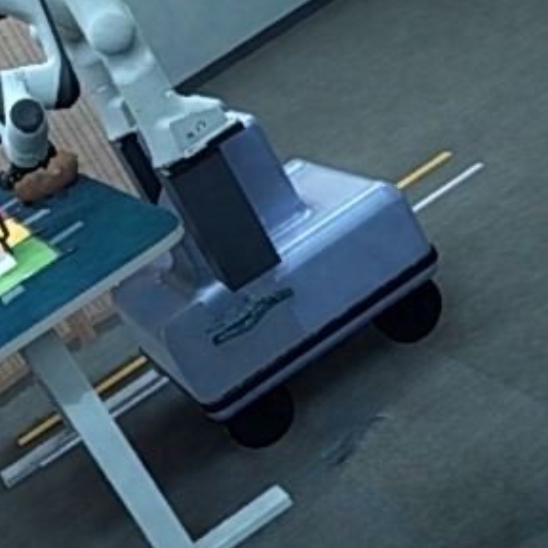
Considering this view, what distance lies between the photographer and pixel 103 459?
2.60 meters

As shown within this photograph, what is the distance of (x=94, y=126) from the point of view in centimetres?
403.6

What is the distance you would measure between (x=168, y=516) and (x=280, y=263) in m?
0.67

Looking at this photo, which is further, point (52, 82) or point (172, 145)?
point (172, 145)

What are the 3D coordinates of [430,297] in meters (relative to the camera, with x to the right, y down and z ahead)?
(0.407, 0.062, 3.158)

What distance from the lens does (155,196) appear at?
3241 millimetres

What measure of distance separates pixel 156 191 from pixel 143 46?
0.61 m

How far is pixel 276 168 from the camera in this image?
3.05 m

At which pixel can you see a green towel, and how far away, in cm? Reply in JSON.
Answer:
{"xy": [25, 255], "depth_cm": 269.6}

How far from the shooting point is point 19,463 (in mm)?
3610

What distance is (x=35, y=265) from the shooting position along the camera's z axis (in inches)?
102.19

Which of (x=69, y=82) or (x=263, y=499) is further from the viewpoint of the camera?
(x=263, y=499)

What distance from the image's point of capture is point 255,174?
3.03m

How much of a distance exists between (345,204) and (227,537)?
2.835ft

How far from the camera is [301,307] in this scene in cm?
295.2

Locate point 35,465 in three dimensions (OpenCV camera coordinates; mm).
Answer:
(-727, 585, 3584)

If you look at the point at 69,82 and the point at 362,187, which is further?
the point at 362,187

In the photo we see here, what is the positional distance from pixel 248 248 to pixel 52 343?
566 mm
